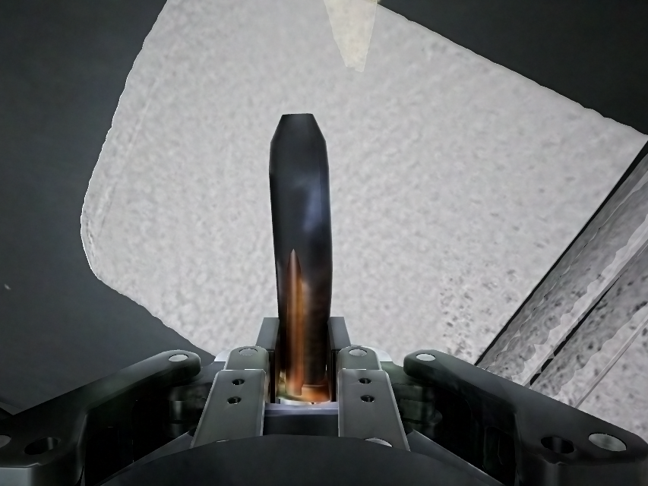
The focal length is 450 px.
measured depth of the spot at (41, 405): 3.8 inches
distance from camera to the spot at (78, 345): 12.0 inches
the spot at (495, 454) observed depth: 4.4 inches
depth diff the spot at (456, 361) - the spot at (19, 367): -7.7 inches
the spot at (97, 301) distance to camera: 11.6 inches
